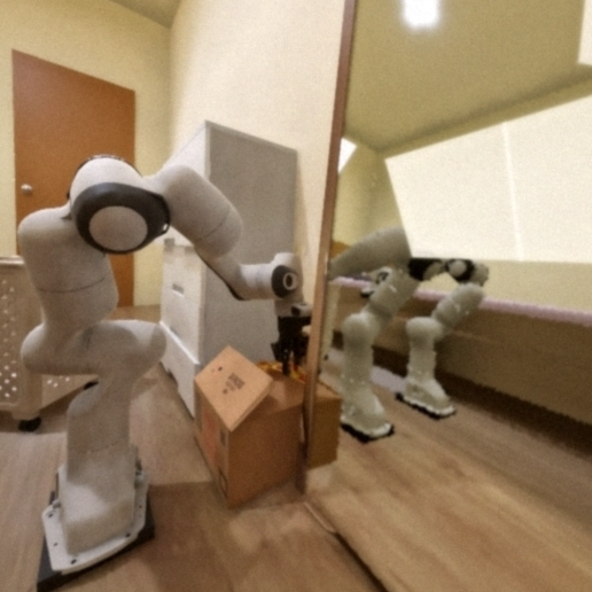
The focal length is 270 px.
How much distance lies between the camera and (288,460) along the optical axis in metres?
0.739

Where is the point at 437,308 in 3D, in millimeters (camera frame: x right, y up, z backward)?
(221, -15, -432)

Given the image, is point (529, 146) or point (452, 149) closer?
point (529, 146)

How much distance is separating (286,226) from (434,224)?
656 millimetres

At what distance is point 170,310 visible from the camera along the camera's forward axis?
1.194 m

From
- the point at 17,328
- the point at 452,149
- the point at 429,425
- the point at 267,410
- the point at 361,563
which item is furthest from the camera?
the point at 17,328

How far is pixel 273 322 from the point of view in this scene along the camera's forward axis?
1.051 m

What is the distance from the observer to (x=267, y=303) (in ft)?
3.354

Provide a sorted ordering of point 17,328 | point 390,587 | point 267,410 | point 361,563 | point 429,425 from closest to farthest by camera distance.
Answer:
point 429,425 < point 390,587 < point 361,563 < point 267,410 < point 17,328

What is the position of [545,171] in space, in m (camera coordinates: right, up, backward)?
(0.303, 0.154, -0.323)

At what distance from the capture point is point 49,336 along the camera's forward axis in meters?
0.490

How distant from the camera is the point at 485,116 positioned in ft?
1.217

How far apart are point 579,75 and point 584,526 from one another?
0.494 meters

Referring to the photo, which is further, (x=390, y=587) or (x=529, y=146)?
(x=390, y=587)

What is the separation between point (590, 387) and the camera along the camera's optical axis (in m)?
0.304

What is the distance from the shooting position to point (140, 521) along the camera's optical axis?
0.580 meters

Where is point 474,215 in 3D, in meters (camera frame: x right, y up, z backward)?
(0.256, 0.119, -0.387)

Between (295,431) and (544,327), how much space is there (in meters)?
0.596

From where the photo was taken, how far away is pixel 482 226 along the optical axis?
1.245 ft

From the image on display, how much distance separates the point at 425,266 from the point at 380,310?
115 mm

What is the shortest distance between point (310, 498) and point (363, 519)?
0.534 ft

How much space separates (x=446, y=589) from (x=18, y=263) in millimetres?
1159

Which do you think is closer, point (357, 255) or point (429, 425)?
point (429, 425)
